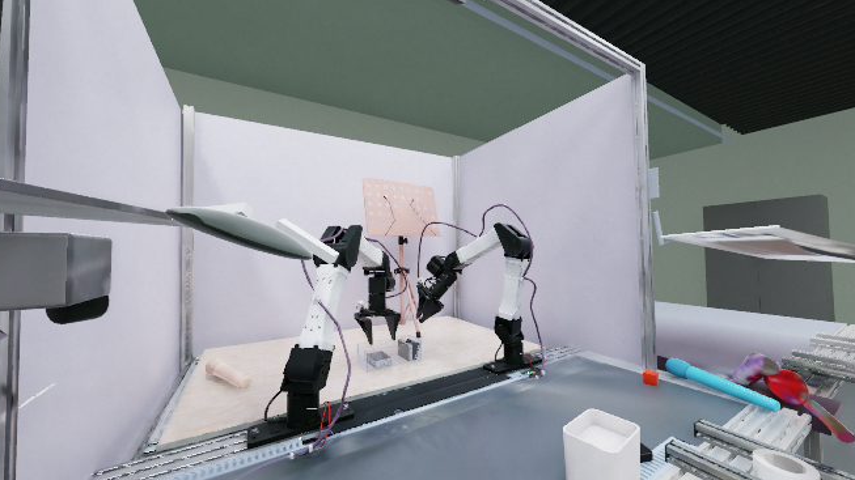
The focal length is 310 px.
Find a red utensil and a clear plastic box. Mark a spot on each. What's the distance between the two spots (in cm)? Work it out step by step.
Red utensil: pixel (783, 381), depth ≈ 72.9 cm
Clear plastic box: pixel (377, 359), depth ≈ 95.9 cm
Offset in the image plane ≈ 101.1 cm
Depth offset = 95.9 − 72.9 = 23.0 cm
Straight-line distance = √(offset in the image plane² + depth offset²) = √(101.1² + 23.0²) = 103.7 cm
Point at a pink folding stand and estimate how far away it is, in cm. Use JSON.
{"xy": [409, 221], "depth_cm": 145.8}
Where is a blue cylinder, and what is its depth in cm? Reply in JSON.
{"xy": [731, 387], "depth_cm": 74.1}
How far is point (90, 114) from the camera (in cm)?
49.8
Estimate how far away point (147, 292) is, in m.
0.775
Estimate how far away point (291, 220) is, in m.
1.371
